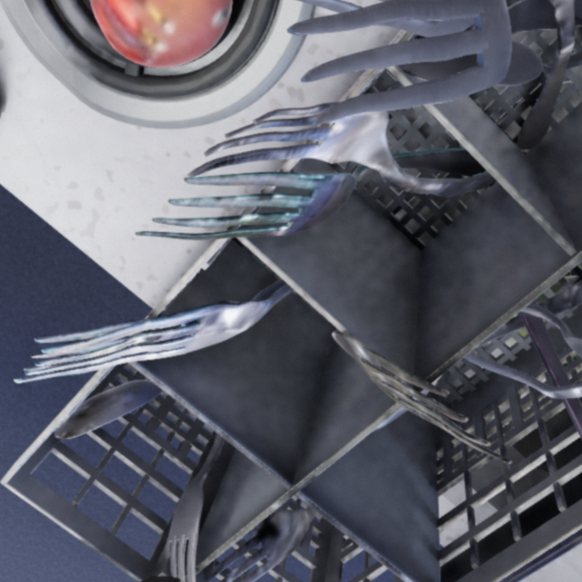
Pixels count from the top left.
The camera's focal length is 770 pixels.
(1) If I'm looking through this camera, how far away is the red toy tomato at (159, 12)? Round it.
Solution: The depth is 24 centimeters.
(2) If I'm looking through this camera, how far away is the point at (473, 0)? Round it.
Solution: The depth is 15 centimeters.
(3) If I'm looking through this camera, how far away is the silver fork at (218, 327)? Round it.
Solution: The depth is 23 centimeters.
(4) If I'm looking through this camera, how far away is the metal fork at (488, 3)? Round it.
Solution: The depth is 15 centimeters.
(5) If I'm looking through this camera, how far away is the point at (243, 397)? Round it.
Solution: The depth is 25 centimeters.
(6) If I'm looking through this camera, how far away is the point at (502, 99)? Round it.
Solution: The depth is 29 centimeters.
